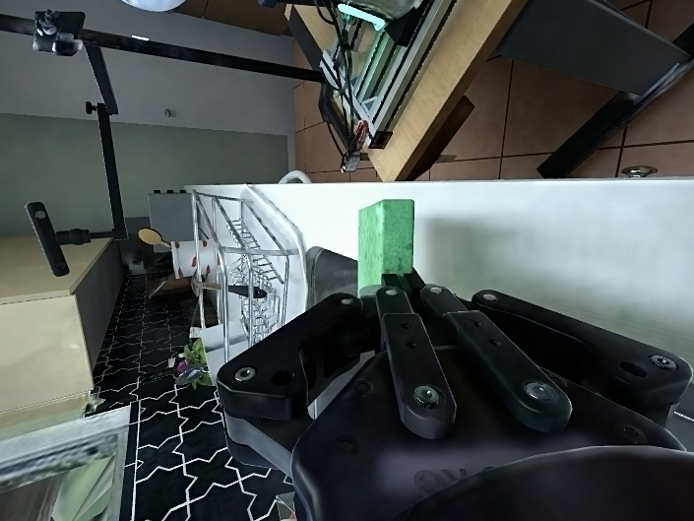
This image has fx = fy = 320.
The green sponge seen at (387, 241) has a depth from the camera of 14.5cm.
The spot at pixel (157, 485) has a depth from the camera of 68.1cm.
The spot at pixel (489, 424) has a depth from the camera of 7.1cm.
The spot at pixel (195, 192) has a depth from the camera of 63.6cm.
The spot at pixel (92, 324) has a depth from the camera of 116.6cm.
The metal dish rack seen at (251, 252) has a depth from the camera of 47.4cm.
The camera depth at the spot at pixel (400, 439) is 6.7cm.
